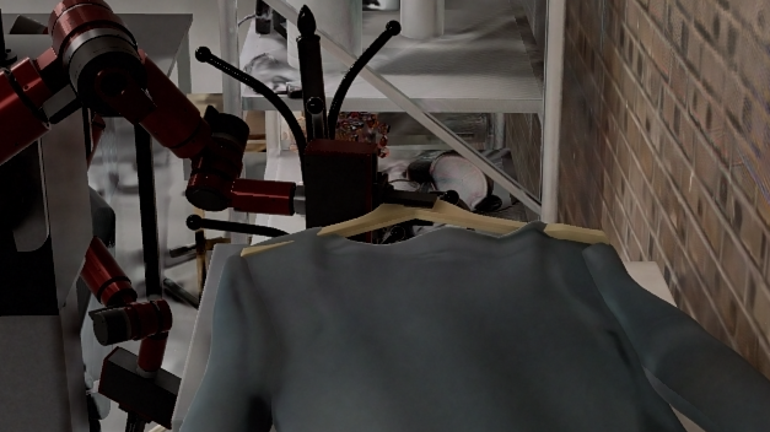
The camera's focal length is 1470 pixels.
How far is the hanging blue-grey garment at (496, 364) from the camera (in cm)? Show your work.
Actual size ≈ 51.3 cm
Endpoints: (207, 364), (751, 364)
Apparent size = 751 - 207 = 544 px
Depth = focal length * actual size / apparent size = 1470 * 51.3 / 544 = 138.6 cm
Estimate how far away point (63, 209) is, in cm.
203.4
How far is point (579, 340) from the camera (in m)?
1.531
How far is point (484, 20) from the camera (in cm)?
320.8
